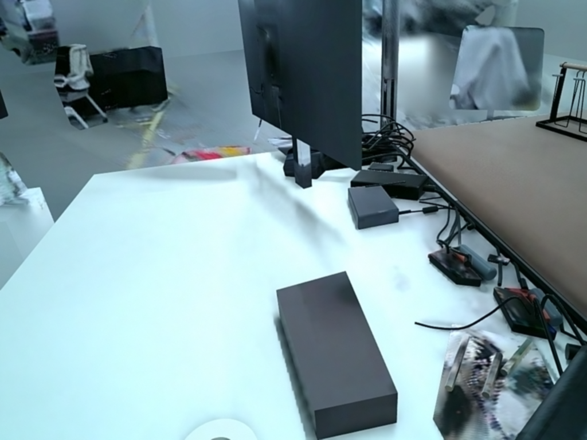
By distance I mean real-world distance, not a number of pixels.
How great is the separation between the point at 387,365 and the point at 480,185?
59.8 cm

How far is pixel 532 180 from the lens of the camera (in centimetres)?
100.9

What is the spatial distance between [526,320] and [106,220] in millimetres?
918

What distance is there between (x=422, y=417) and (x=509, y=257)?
380mm

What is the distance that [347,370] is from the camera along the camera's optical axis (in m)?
0.52

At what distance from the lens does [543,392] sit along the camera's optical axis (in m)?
0.52

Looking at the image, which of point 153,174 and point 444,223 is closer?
point 444,223

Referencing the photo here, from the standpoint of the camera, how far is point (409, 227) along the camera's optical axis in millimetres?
895

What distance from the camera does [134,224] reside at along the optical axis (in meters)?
1.02

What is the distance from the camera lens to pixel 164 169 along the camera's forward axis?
133.8 cm

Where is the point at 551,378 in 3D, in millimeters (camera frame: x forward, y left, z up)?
(540, -324, -199)

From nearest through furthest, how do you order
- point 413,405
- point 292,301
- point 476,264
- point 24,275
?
point 413,405
point 292,301
point 476,264
point 24,275

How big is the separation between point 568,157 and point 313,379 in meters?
0.97

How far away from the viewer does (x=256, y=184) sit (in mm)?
1169

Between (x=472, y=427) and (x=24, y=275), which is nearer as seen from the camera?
(x=472, y=427)

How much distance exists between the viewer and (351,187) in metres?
1.05

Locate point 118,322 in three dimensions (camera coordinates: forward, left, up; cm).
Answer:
(71.2, 28.9, -16.9)

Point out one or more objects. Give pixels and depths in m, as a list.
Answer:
- small computer (365, 203): 0.935 m
- cup holder (555, 110): 1.341 m
- long dark box (341, 374): 0.511 m
